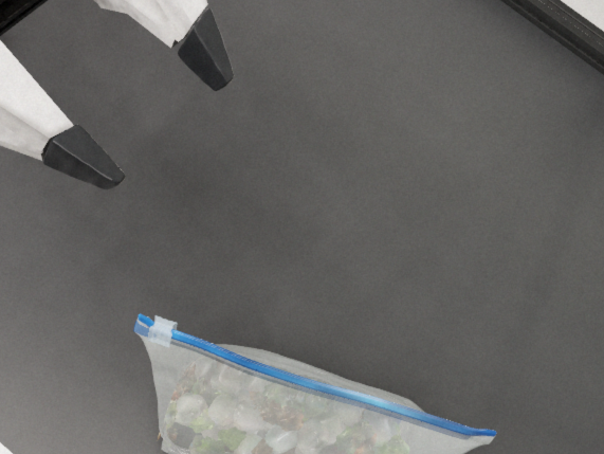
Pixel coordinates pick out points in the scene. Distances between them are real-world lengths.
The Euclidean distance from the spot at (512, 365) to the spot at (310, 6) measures 12.8 in.
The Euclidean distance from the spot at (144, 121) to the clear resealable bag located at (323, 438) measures 11.7 in.
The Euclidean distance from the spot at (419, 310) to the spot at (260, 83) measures 8.4 in.
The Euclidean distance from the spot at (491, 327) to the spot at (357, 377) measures 4.2 in.
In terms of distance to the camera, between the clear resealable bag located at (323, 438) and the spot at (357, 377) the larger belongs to the spot at (357, 377).
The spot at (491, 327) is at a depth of 28.5 in.
